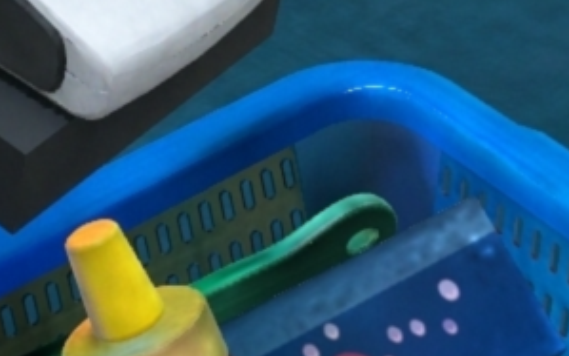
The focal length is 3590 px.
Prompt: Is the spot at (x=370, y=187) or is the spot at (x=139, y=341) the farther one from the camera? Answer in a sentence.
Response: Between the spot at (x=139, y=341) and the spot at (x=370, y=187), the one that lies farther from the camera is the spot at (x=370, y=187).

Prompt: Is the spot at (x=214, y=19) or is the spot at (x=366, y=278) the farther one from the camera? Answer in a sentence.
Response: Between the spot at (x=366, y=278) and the spot at (x=214, y=19), the one that lies farther from the camera is the spot at (x=366, y=278).

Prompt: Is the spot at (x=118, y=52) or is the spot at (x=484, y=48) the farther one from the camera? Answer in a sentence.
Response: Between the spot at (x=484, y=48) and the spot at (x=118, y=52), the one that lies farther from the camera is the spot at (x=484, y=48).

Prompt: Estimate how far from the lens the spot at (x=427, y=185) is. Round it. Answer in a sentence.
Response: From where the picture was taken, the spot at (x=427, y=185) is about 104 centimeters away.

